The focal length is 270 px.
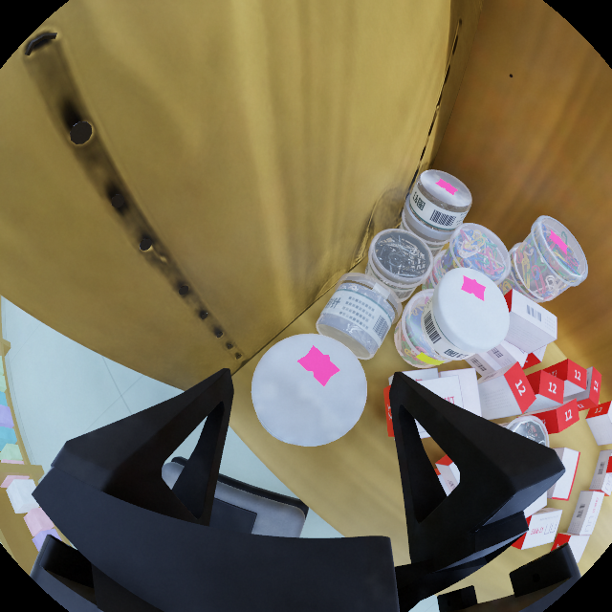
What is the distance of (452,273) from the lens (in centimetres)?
15.4

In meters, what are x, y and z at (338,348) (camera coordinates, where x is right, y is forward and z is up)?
(0.016, 0.135, -0.022)

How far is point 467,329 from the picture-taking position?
137mm

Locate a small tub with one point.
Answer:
(448, 204)

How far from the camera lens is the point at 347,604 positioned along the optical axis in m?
0.02

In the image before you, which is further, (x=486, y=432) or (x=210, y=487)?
(x=210, y=487)

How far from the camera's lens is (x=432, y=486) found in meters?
0.07

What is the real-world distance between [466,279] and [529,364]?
0.424 ft

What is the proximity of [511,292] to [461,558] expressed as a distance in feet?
0.58

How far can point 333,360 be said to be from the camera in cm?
13.2

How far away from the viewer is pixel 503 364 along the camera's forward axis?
18.0 cm

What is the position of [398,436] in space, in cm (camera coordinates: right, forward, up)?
(3.7, 9.5, -5.3)

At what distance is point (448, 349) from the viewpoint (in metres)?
0.15

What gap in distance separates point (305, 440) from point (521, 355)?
18.6cm

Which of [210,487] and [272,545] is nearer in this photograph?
[272,545]

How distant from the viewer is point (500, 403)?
0.16 meters

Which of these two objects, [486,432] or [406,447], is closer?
[486,432]

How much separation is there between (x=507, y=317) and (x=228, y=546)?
18.4 cm
